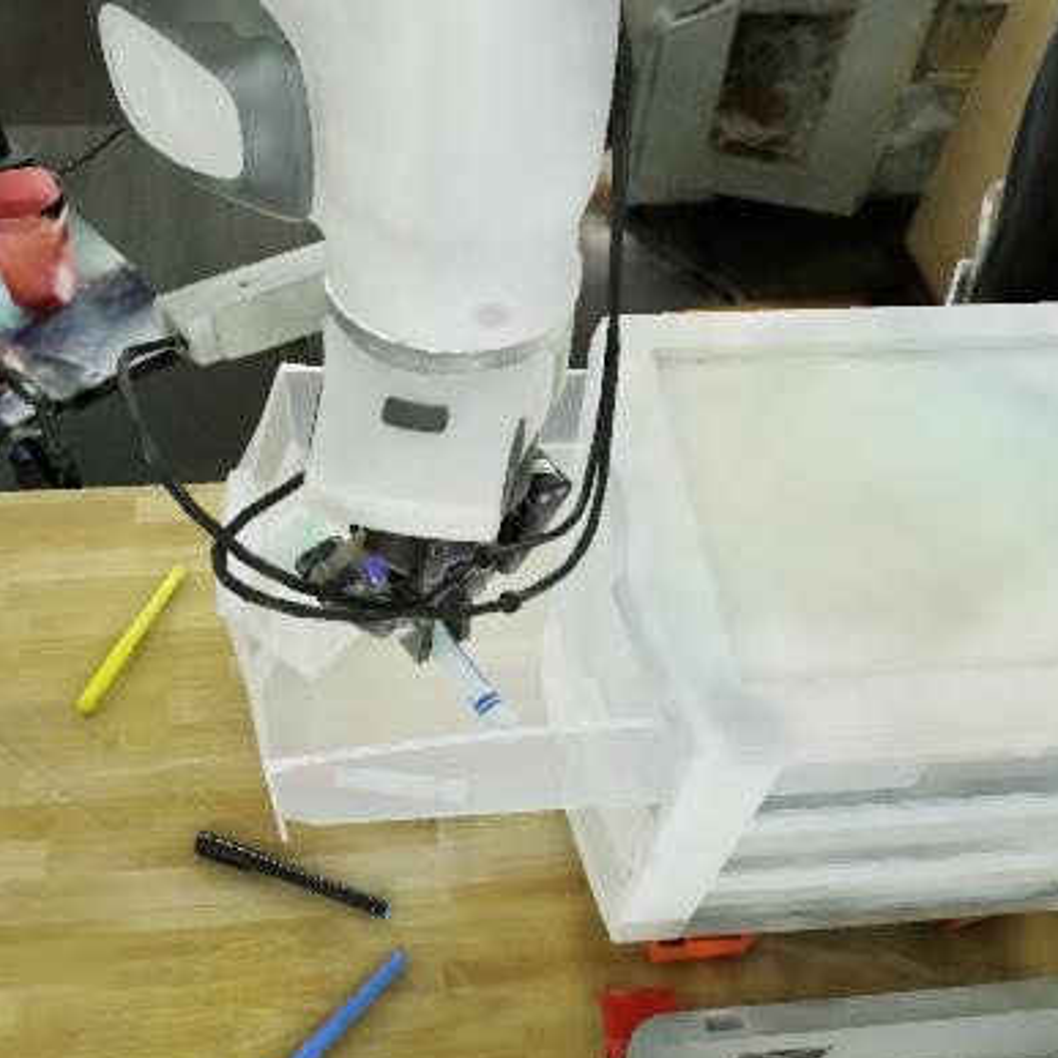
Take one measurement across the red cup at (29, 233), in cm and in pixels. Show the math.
Physical span ≈ 13.0 cm
Endpoints: (8, 169), (54, 308)
Span in the image = √((54 − 8)² + (308 − 169)²) = 146 px
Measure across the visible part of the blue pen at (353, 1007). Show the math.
Physical span ≈ 7.5 cm
Endpoints: (314, 1048), (405, 956)
Span in the image = √((405 − 314)² + (1048 − 956)²) = 129 px
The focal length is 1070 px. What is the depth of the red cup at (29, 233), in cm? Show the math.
Depth = focal length × physical span ÷ span in the image = 1070 × 13.0 ÷ 146 = 95.3 cm
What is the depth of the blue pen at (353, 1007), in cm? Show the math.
Depth = focal length × physical span ÷ span in the image = 1070 × 7.5 ÷ 129 = 62.2 cm
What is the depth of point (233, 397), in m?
2.02
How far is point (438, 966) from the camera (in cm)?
67.7
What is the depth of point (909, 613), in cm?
49.0
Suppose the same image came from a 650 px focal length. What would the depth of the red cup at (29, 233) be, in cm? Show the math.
Depth = focal length × physical span ÷ span in the image = 650 × 13.0 ÷ 146 = 57.9 cm
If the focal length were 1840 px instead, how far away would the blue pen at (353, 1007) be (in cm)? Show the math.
Depth = focal length × physical span ÷ span in the image = 1840 × 7.5 ÷ 129 = 107.0 cm
